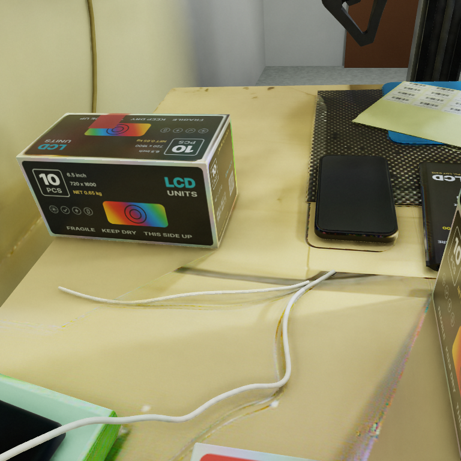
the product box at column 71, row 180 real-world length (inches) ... 8.0
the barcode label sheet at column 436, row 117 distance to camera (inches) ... 23.1
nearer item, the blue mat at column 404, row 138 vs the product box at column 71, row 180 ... product box
